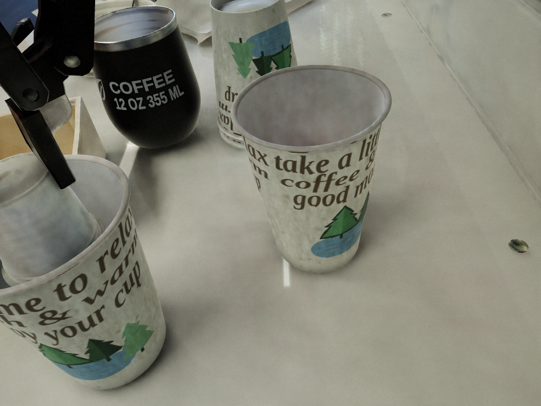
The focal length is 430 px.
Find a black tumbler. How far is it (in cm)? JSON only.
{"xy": [163, 100], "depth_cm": 37.1}
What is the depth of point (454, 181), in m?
0.35
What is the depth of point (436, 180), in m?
0.35
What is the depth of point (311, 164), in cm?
21.9
